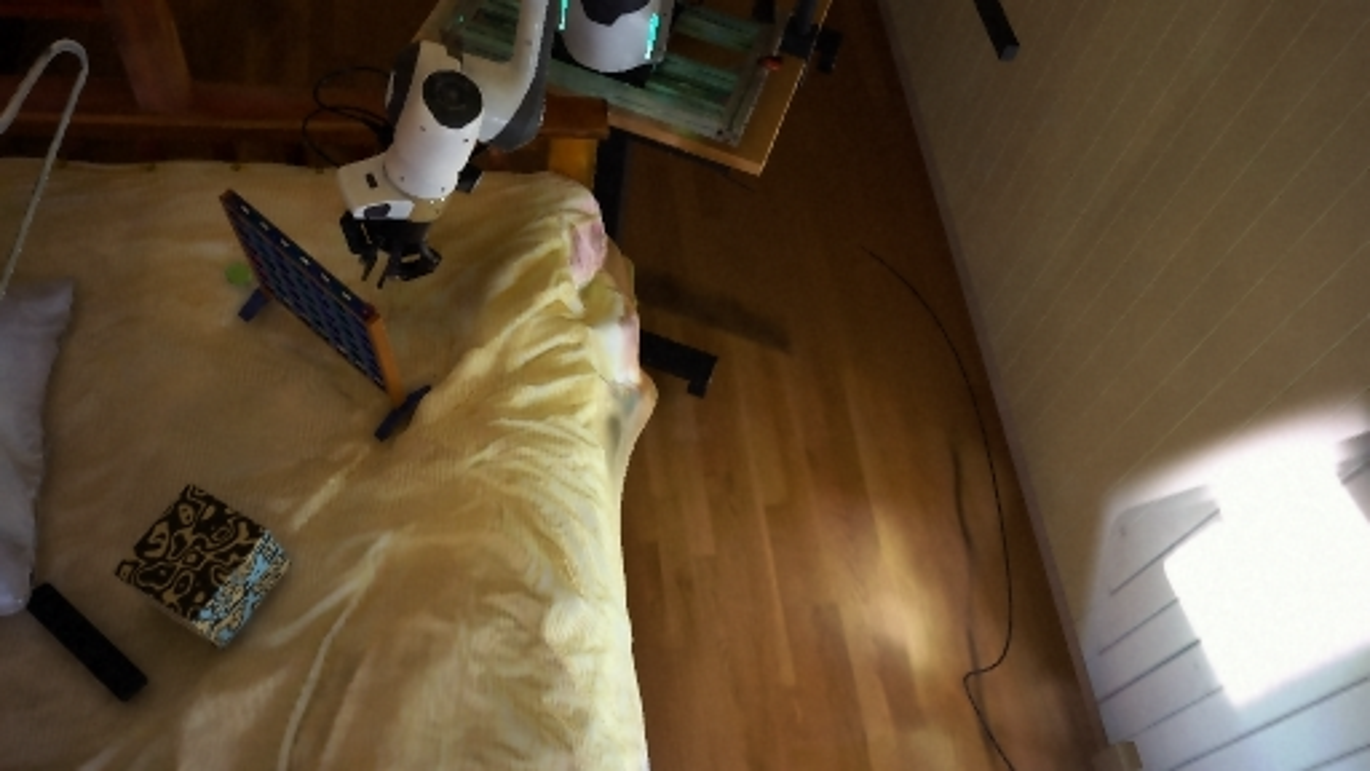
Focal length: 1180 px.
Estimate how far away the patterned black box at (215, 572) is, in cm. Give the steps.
Real size: about 14.8 cm
Edge pixels: (155, 525), (256, 605)
Size in pixels = sqrt((256 - 155)^2 + (605 - 525)^2) = 129 px
Distance = focal length * real size / size in pixels = 1180 * 14.8 / 129 = 135.4 cm
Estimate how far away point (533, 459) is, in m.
1.518
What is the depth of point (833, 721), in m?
2.237
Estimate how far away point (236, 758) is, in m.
1.321
